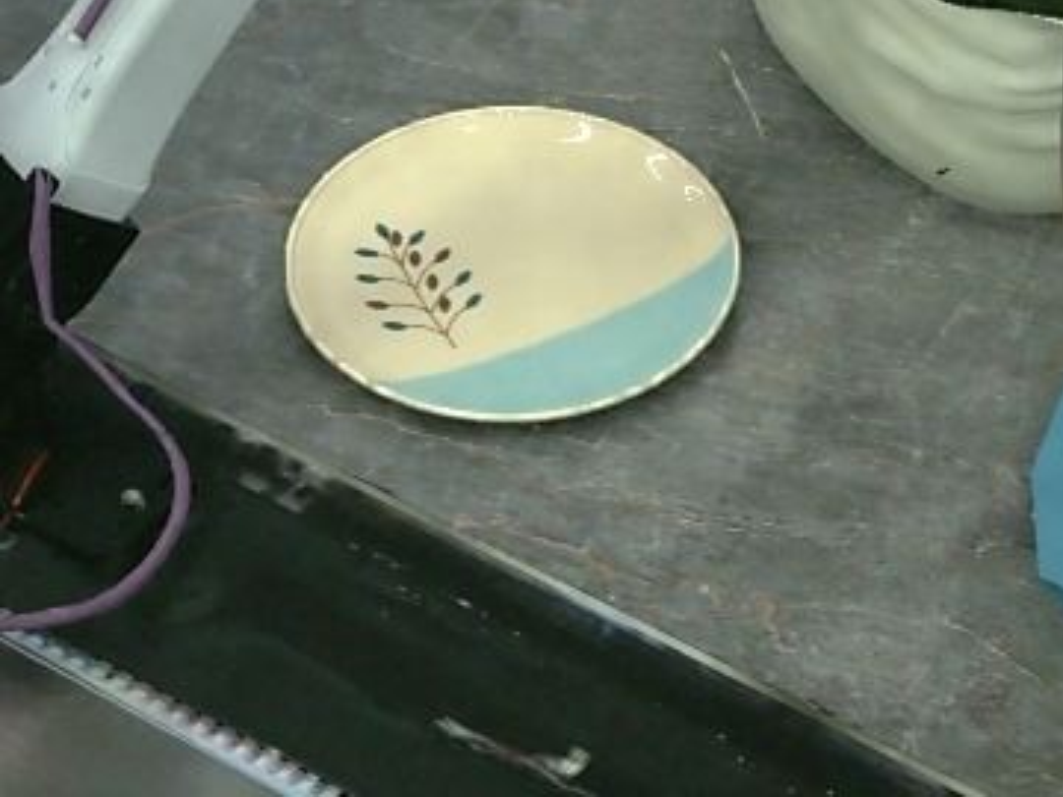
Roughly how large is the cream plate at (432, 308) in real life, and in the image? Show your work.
Actual span ≈ 21.1 cm
Edge pixels: (283, 264), (741, 264)
Span in pixels = 741 − 283 = 458 px
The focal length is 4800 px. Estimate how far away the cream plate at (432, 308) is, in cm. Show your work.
Depth = focal length × actual span ÷ span in pixels = 4800 × 21.1 ÷ 458 = 221.1 cm
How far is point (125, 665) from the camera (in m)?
2.038
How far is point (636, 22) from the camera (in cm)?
237.2
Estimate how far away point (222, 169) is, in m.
2.277
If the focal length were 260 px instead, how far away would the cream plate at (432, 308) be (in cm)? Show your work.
Depth = focal length × actual span ÷ span in pixels = 260 × 21.1 ÷ 458 = 12.0 cm
